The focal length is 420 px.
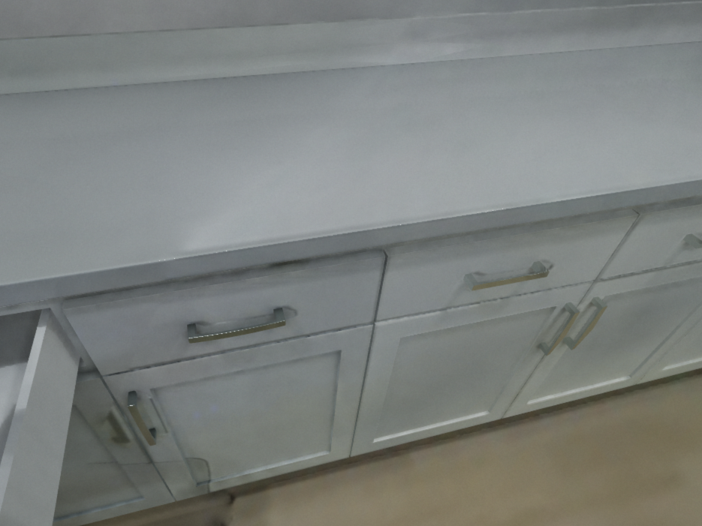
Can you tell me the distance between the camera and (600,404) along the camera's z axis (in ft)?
4.942

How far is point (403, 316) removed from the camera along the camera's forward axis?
79.6 centimetres

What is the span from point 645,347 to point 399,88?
1005mm

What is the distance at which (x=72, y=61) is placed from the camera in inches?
34.11

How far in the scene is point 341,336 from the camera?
779 millimetres

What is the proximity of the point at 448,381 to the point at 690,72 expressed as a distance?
3.281 feet

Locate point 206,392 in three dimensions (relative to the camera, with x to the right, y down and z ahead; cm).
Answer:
(-27.9, 25.0, 78.2)

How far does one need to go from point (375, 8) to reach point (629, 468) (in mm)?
1486

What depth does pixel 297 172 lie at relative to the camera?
2.299 ft

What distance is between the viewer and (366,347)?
0.829 metres

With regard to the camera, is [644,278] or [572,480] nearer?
[644,278]

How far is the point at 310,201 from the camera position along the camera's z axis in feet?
2.102

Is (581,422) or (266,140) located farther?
(581,422)

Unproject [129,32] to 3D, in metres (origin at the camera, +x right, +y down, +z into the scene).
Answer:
(-0.478, -0.495, 0.876)

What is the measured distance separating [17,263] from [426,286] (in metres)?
0.610

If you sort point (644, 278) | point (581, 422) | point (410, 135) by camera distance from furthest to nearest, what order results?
point (581, 422), point (644, 278), point (410, 135)

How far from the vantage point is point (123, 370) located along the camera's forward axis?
25.78 inches
